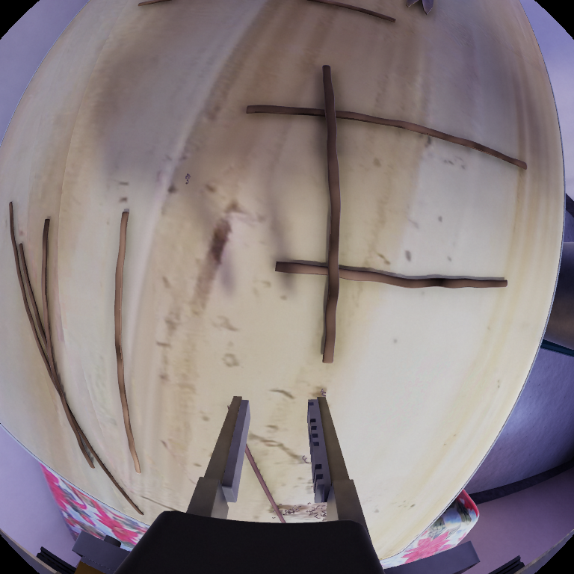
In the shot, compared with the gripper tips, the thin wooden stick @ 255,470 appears lower.
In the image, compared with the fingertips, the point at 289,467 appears lower.
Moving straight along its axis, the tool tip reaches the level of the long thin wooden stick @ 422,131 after 7cm.
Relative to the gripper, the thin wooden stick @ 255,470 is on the left.
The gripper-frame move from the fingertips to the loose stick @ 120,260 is 10cm to the left, 6cm up and 6cm forward.
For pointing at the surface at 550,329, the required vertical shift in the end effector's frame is down.
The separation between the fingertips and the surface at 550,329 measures 39cm.
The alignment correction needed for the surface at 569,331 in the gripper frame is 37cm to the right and 3cm down.
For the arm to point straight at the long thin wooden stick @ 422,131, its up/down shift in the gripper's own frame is 14cm up.
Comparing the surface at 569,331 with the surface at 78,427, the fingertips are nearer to the surface at 78,427.
